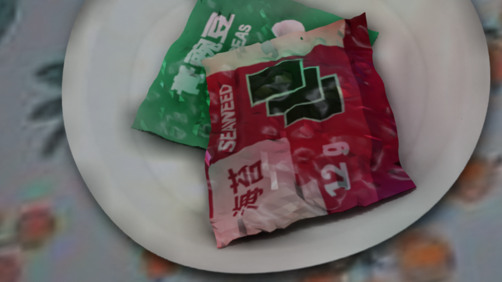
sensor-to-red snack packet located at column 265, row 109 distance:
37.8 in.
width of the red snack packet located at column 265, row 109 in scene:
3.6 in.
